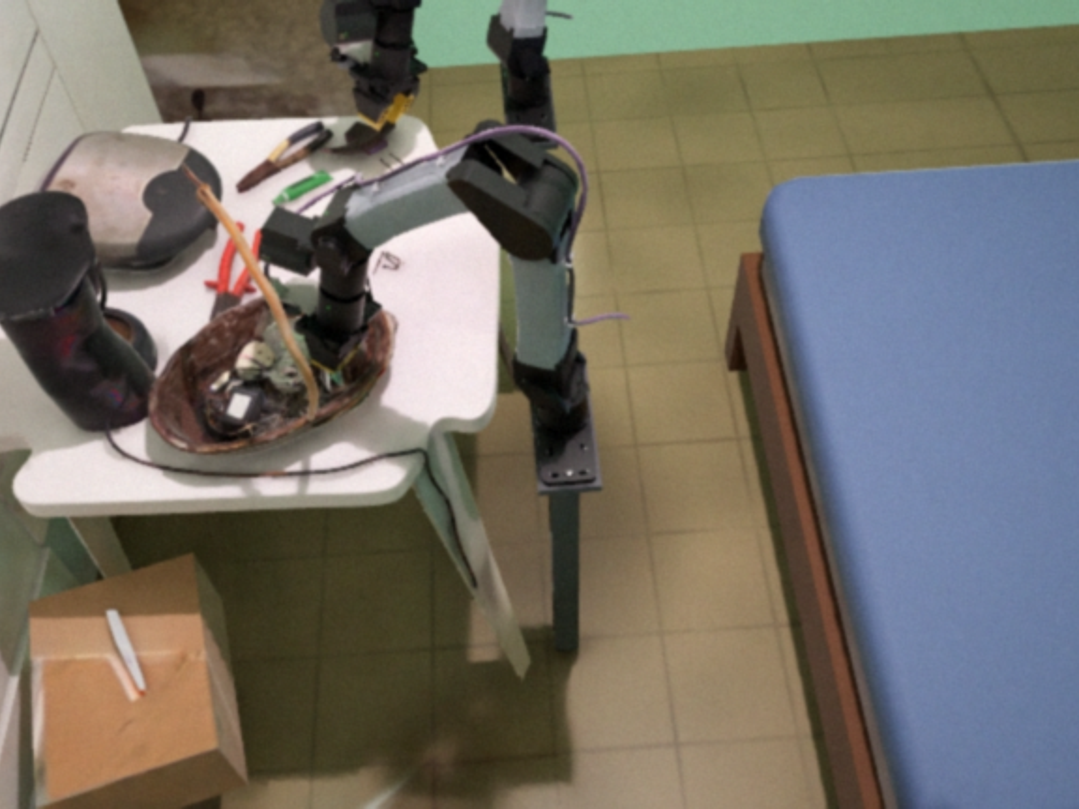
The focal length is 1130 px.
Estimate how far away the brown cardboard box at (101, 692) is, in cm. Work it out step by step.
Physical span ≈ 27.5 cm
Edges: (31, 702), (232, 674)
Span in the image = √((232 − 31)² + (702 − 674)²) = 203 px
Distance from the camera = focal length × physical span ÷ span in the image = 1130 × 27.5 ÷ 203 = 153.1 cm
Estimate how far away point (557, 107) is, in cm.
299.6
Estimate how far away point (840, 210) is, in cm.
195.8
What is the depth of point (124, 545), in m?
2.23
